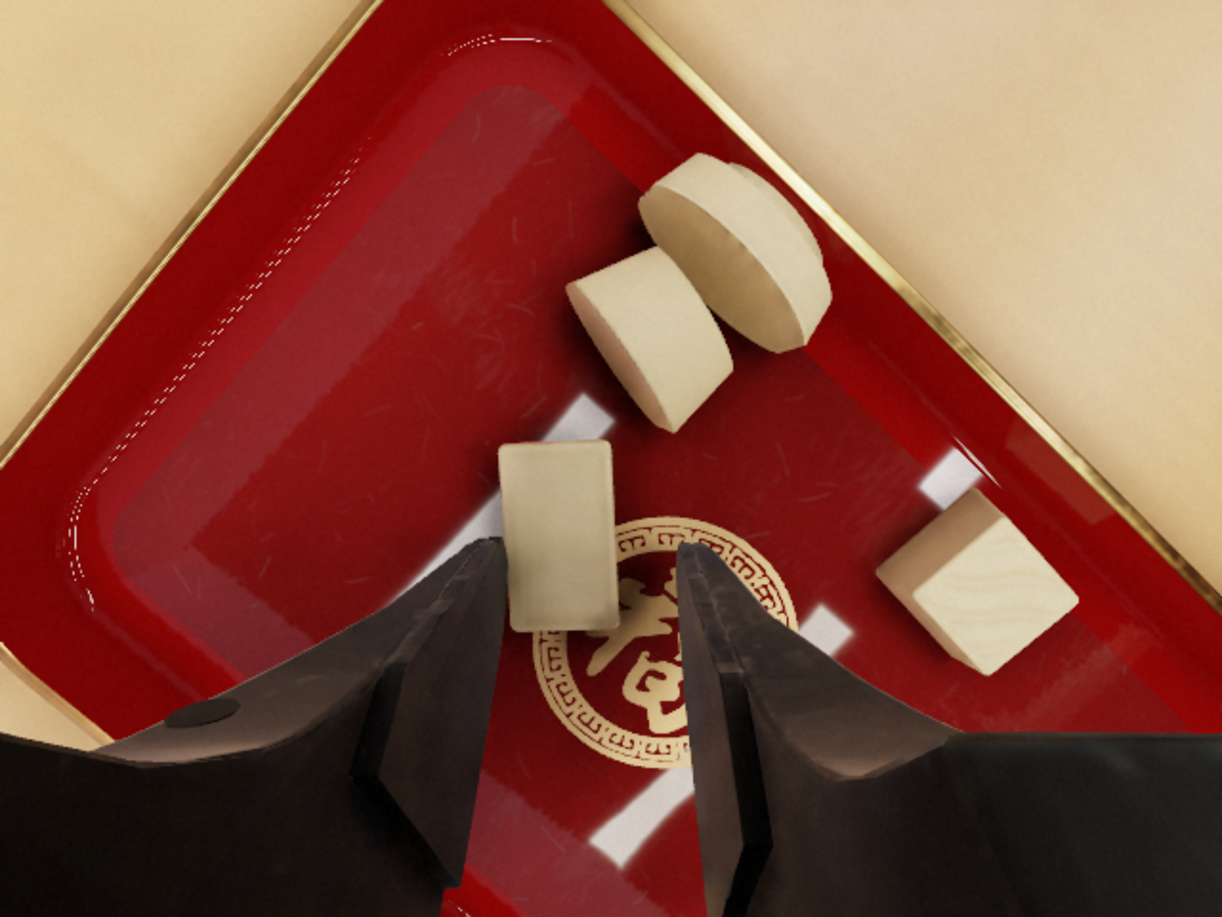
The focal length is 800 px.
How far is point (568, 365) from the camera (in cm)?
15.9
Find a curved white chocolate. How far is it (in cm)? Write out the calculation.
Pixel: (730, 274)
Edge pixels: (677, 168), (813, 332)
Size in pixels = sqrt((813 - 677)^2 + (332 - 168)^2) = 213 px
Actual size ≈ 3.6 cm
Distance from the camera = focal length * actual size / size in pixels = 800 * 3.6 / 213 = 13.5 cm
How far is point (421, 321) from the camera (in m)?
0.158
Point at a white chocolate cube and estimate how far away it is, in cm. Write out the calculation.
Pixel: (1012, 602)
Edge pixels: (927, 630), (1027, 540)
Size in pixels = sqrt((1027 - 927)^2 + (630 - 540)^2) = 135 px
Actual size ≈ 2.7 cm
Distance from the camera = focal length * actual size / size in pixels = 800 * 2.7 / 135 = 16.0 cm
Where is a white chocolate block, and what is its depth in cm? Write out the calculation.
Pixel: (550, 585)
Edge pixels: (554, 441), (563, 630)
Size in pixels = sqrt((563 - 554)^2 + (630 - 441)^2) = 189 px
Actual size ≈ 3.7 cm
Distance from the camera = focal length * actual size / size in pixels = 800 * 3.7 / 189 = 15.7 cm
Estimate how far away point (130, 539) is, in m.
0.167
